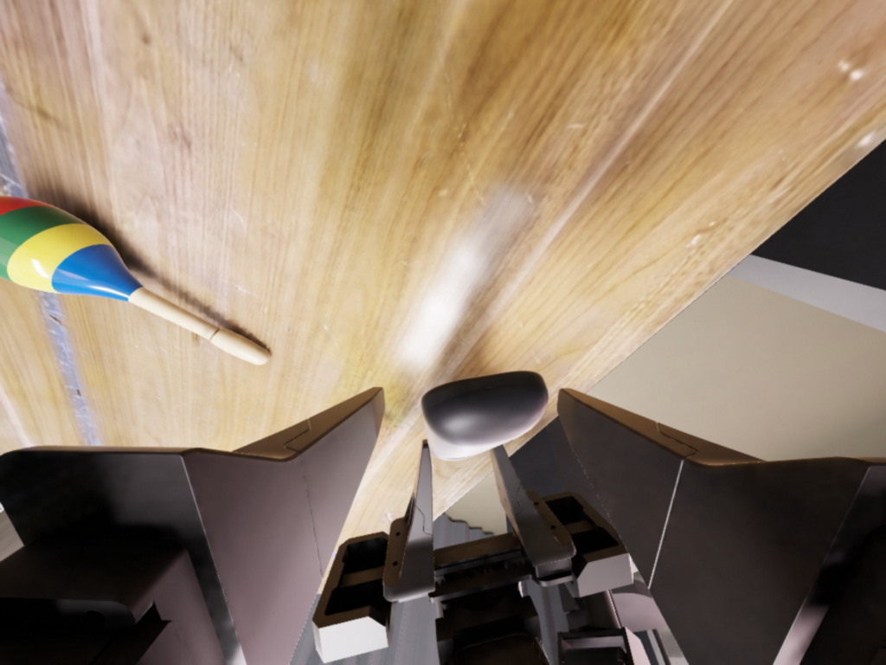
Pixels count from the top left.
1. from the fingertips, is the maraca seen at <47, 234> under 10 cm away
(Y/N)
N
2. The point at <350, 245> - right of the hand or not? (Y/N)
N
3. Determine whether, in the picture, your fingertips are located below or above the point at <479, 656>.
above
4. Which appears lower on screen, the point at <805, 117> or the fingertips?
the fingertips
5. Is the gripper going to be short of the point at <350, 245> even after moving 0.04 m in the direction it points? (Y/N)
Y
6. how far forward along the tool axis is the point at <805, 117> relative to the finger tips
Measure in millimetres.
66 mm
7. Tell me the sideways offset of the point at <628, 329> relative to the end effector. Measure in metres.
0.125 m right
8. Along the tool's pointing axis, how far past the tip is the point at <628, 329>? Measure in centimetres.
10.0 cm
